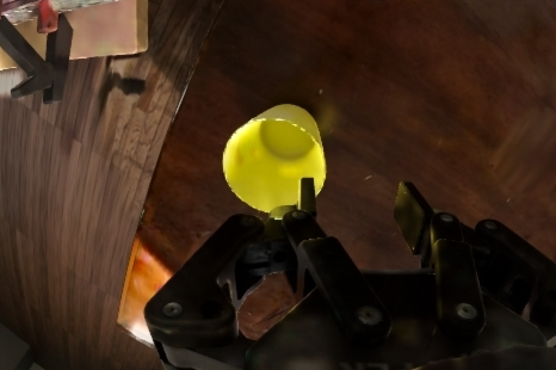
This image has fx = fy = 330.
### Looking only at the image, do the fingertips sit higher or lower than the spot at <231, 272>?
higher

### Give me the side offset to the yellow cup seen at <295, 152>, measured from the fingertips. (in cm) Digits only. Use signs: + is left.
3.4

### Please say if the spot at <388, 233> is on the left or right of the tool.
right

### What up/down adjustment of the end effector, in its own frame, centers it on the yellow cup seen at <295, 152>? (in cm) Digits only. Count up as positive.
-2.9

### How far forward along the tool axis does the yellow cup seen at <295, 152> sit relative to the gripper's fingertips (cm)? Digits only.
15.3

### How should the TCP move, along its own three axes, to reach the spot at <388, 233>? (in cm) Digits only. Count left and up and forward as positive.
[-6.9, -12.2, 15.1]

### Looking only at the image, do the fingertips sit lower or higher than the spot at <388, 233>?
higher

